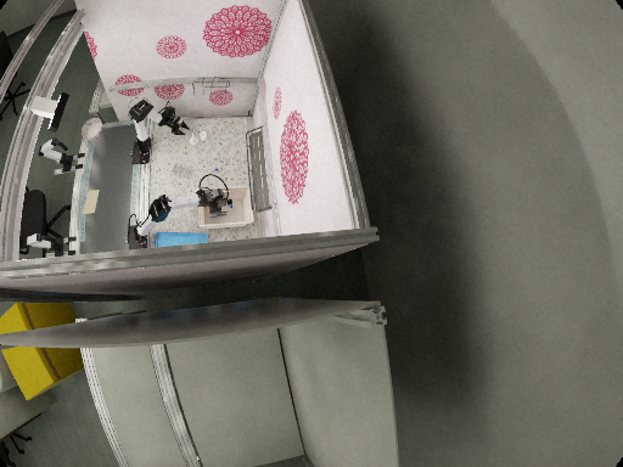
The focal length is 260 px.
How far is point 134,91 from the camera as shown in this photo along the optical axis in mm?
1278

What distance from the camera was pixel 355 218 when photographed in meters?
0.547

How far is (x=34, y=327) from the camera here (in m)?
1.007

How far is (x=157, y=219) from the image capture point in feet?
3.776

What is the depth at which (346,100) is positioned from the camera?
8.660 feet

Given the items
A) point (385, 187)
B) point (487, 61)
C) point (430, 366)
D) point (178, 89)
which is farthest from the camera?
point (385, 187)

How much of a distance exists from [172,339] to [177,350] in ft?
3.900

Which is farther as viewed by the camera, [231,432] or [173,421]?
[231,432]

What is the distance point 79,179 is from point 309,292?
7.130 feet

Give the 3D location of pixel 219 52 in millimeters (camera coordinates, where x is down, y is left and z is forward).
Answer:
(-1033, 525, 1202)

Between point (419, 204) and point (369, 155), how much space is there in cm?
79.8

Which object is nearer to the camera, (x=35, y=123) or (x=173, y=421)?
(x=35, y=123)

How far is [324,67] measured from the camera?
2.041ft

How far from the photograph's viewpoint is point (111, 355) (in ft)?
3.834

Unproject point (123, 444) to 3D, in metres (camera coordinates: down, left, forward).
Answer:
(1.386, 1.234, 1.016)

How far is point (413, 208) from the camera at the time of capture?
1.927 meters

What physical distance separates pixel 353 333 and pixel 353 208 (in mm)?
343
